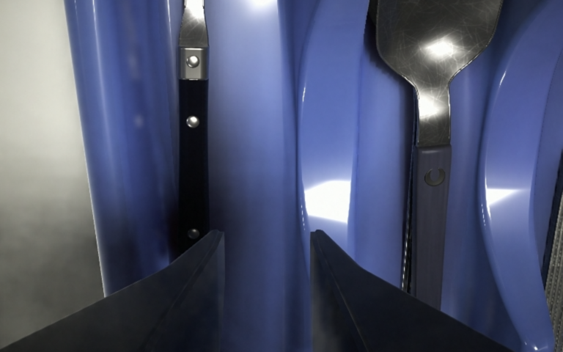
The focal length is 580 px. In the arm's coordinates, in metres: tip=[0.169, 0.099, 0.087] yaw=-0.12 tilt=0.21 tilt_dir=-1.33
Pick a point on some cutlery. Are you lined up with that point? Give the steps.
Cutlery: pixel (410, 28)
Going straight down, the gripper lands at: (254, 143)
Gap right in the image ≈ 0.052 m
Gap up in the image ≈ 0.040 m
Image right, in the arm's axes = (cos(yaw), sin(yaw)) = (cos(-0.12), sin(-0.12)) = (0.993, -0.120)
Image up, in the arm's axes = (-sin(yaw), cos(yaw)) = (0.120, 0.993)
Move = gap right × image right + gap up × image up = 0.052 × (0.993, -0.120) + 0.040 × (0.120, 0.993) = (0.056, 0.033) m
Target = tip + move = (0.169, 0.099) + (0.056, 0.033) = (0.225, 0.132) m
Distance to move = √(0.056² + 0.033²) = 0.065 m
Lined up (within 0.02 m)? 0.065 ≥ 0.02, so no
